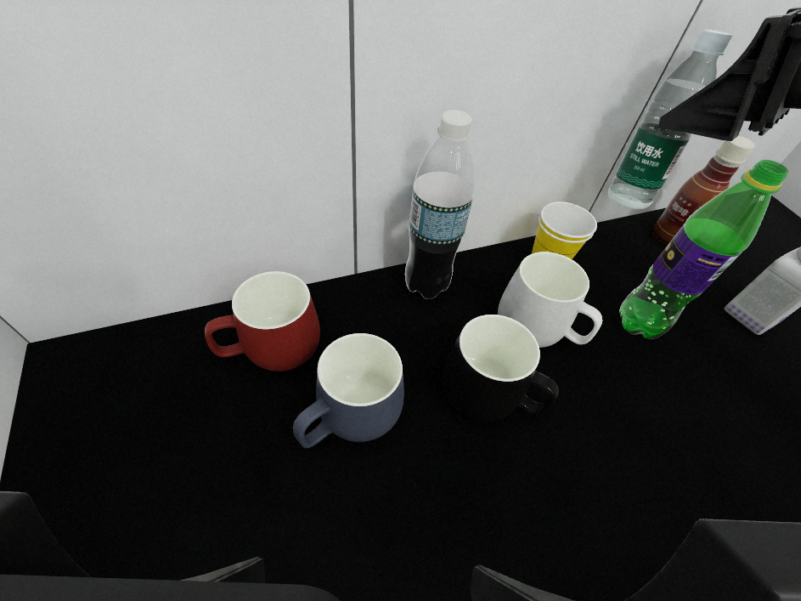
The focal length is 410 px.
[request] Is the blue-gray cup near (x=352, y=381) leftward or rightward of the gripper?
(A) right (B) left
[reply] B
[request] Along the gripper's pointing direction, how far is the fingertip plane from the cola bottle near (x=425, y=268)?
(A) 28.5 cm (B) 40.3 cm (C) 57.1 cm (D) 80.9 cm
[reply] B
[request] Fingertips to the red mug near (x=287, y=315), what's the distance?
(A) 26.5 cm (B) 64.2 cm (C) 41.2 cm
[reply] C
[request] Sideways and up-down adjustment to point the claw at the cola bottle near (x=425, y=268)?
(A) right: 5.3 cm / up: 2.7 cm (B) left: 5.3 cm / down: 2.7 cm (C) right: 5.3 cm / down: 2.7 cm (D) left: 5.3 cm / up: 2.7 cm
[reply] A
[request] Figure out whether the black mug near (x=499, y=347) lies left or right of the hand.
(A) left (B) right
[reply] B
